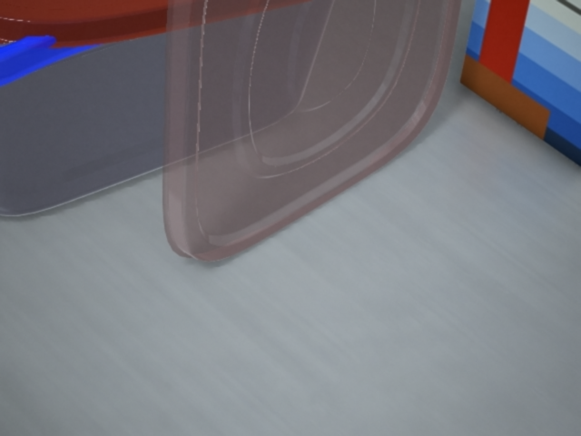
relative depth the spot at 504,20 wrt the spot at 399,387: 0.07m
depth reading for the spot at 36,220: 0.52m
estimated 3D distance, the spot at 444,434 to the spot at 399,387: 0.02m
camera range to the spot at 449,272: 0.51m
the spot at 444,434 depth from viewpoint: 0.47m
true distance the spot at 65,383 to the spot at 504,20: 0.20m
